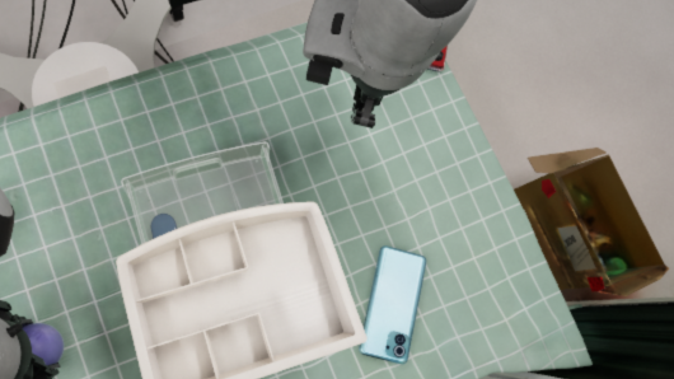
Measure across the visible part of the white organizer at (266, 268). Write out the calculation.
Actual span ~ 21.2 cm
Edge pixels: (123, 300), (329, 232)
Apparent span = sqrt((329 - 123)**2 + (300 - 232)**2) = 217 px
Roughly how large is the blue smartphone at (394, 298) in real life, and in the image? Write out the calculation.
Actual span ~ 16.3 cm
Edge pixels: (382, 359), (404, 250)
Apparent span = sqrt((404 - 382)**2 + (359 - 250)**2) = 111 px
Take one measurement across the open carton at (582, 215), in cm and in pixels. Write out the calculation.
Actual span ~ 40.9 cm
Edge pixels: (552, 154), (623, 296)
Apparent span = sqrt((623 - 552)**2 + (296 - 154)**2) = 159 px
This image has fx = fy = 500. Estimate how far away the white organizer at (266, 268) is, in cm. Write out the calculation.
Distance = focal length * actual span / apparent span = 500 * 21.2 / 217 = 48.8 cm
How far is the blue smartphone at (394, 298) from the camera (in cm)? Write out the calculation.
Distance = focal length * actual span / apparent span = 500 * 16.3 / 111 = 73.4 cm
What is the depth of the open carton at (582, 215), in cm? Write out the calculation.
Distance = focal length * actual span / apparent span = 500 * 40.9 / 159 = 128.6 cm
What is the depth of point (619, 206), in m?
1.381
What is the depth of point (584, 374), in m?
0.719
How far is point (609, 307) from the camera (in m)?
1.338
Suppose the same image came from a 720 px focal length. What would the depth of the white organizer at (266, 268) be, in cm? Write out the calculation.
Distance = focal length * actual span / apparent span = 720 * 21.2 / 217 = 70.3 cm
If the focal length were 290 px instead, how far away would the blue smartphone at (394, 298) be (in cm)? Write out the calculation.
Distance = focal length * actual span / apparent span = 290 * 16.3 / 111 = 42.6 cm
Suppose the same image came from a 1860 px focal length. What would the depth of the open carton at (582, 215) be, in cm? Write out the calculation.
Distance = focal length * actual span / apparent span = 1860 * 40.9 / 159 = 478.5 cm
